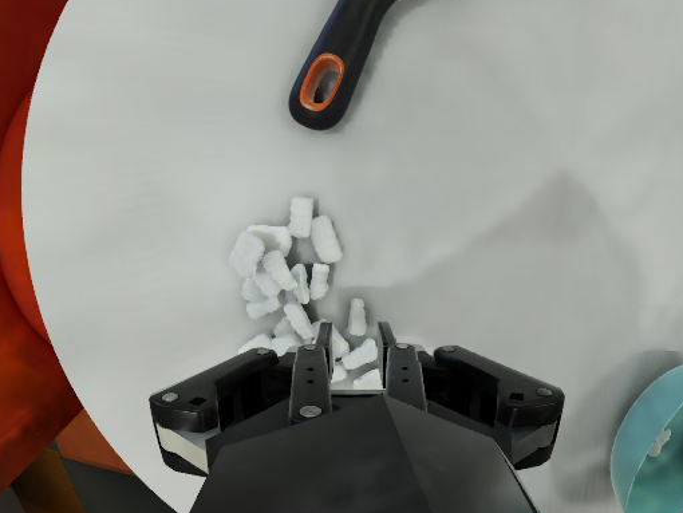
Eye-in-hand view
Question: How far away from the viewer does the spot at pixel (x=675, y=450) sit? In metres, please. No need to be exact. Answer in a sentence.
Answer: The depth is 0.25 m.

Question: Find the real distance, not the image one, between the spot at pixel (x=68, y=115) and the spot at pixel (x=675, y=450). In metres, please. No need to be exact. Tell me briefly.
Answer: approx 0.66 m

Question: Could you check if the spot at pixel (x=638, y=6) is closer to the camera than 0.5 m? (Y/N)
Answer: Y

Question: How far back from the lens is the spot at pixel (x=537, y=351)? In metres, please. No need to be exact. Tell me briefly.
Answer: Approximately 0.25 m.

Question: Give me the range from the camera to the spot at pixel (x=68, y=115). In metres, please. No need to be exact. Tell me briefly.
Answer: Around 0.24 m.

